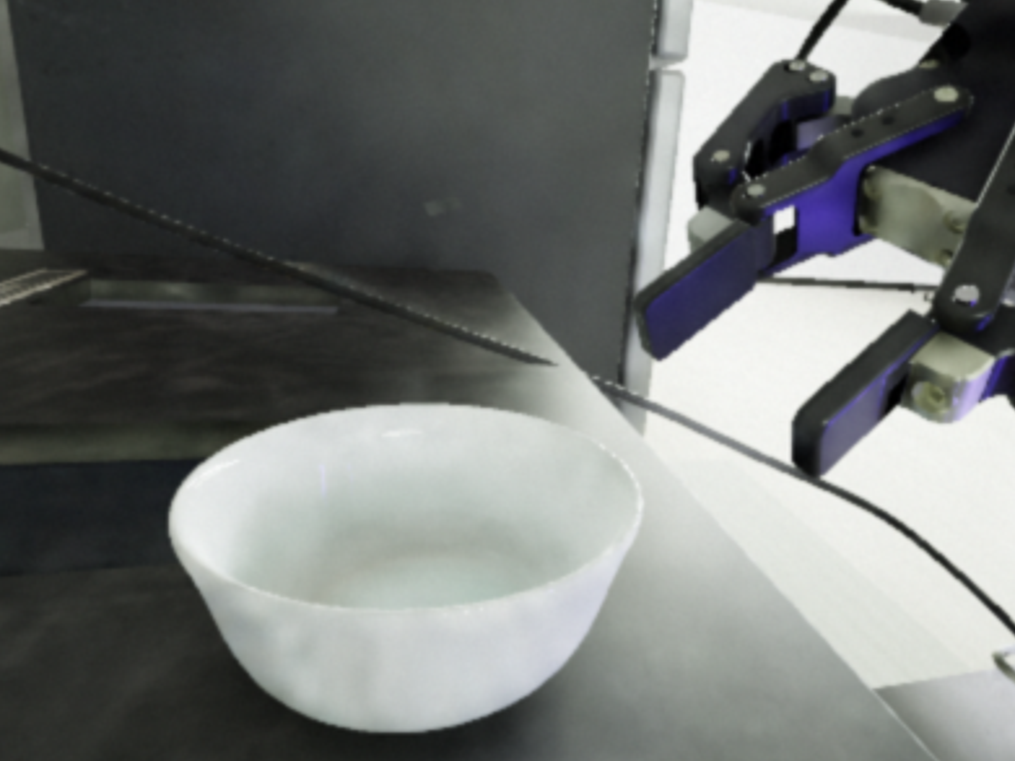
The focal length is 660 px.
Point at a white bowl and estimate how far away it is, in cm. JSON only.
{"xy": [330, 596], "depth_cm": 19.8}
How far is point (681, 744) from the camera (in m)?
0.166
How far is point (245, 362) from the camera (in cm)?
43.0
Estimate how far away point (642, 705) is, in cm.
17.7
